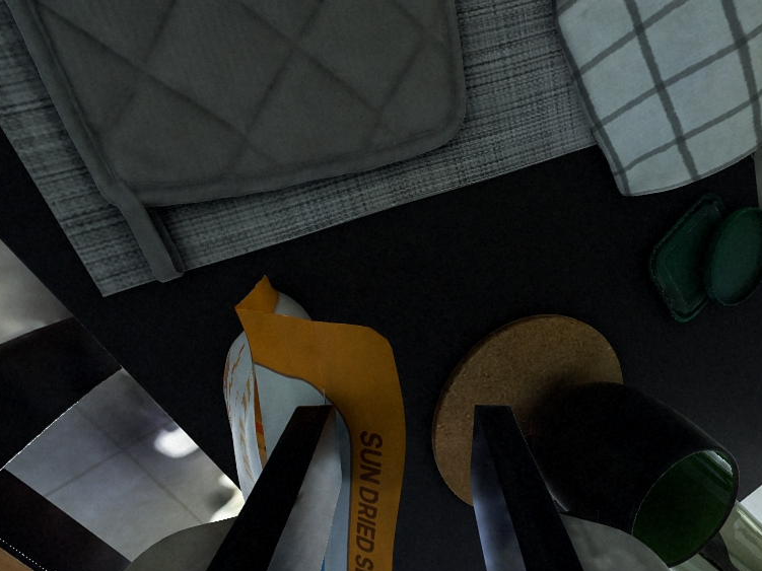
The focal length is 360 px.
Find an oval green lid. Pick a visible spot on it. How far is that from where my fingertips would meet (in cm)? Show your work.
Where the fingertips would meet: pixel (404, 442), depth ≈ 7.8 cm
Oval green lid: pixel (732, 271), depth ≈ 33.3 cm
Forward = object depth - fingertip depth = 33.3 - 7.8 = 25.5 cm
Right of the fingertips ≈ 29.2 cm
Down from the fingertips ≈ -7.4 cm
Total distance = sqrt(forward^2 + right^2 + down^2) = sqrt(25.5^2 + 29.2^2 + (-7.4)^2) = 39.5 cm
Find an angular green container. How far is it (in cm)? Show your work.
Location: (682, 281)
Edges: (671, 314), (694, 201)
Size in the image = sqrt((694 - 671)^2 + (314 - 201)^2) = 115 px
Real size ≈ 9.6 cm
Depth = focal length * real size / size in the image = 360 * 9.6 / 115 = 30.1 cm
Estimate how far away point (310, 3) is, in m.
0.187
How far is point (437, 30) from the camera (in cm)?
21.0
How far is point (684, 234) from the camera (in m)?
0.308
